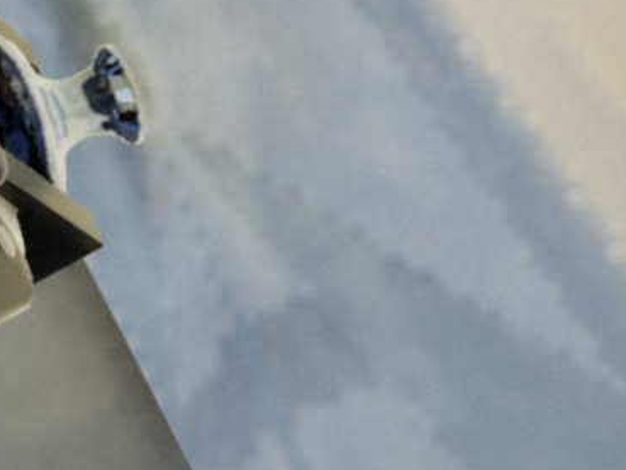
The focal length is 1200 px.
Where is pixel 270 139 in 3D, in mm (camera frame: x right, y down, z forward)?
(-6, -13, 165)

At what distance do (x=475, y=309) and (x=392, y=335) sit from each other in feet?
0.068

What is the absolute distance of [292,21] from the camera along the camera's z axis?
0.148 meters

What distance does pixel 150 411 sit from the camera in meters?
1.021

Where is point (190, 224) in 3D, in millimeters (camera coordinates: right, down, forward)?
(-20, -2, 202)

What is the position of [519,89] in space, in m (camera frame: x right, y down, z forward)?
(0.021, -0.015, 0.121)

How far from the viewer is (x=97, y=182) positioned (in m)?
0.238

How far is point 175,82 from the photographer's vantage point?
18.7 centimetres

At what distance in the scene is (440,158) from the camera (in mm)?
130

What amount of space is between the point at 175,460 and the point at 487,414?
0.890 m

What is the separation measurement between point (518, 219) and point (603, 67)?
19.4 cm

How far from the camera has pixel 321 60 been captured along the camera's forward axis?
5.72 inches

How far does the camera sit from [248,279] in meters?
0.188

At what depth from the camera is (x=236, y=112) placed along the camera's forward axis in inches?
6.75

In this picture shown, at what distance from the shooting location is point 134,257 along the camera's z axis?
0.233 meters

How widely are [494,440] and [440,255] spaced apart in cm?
2.2
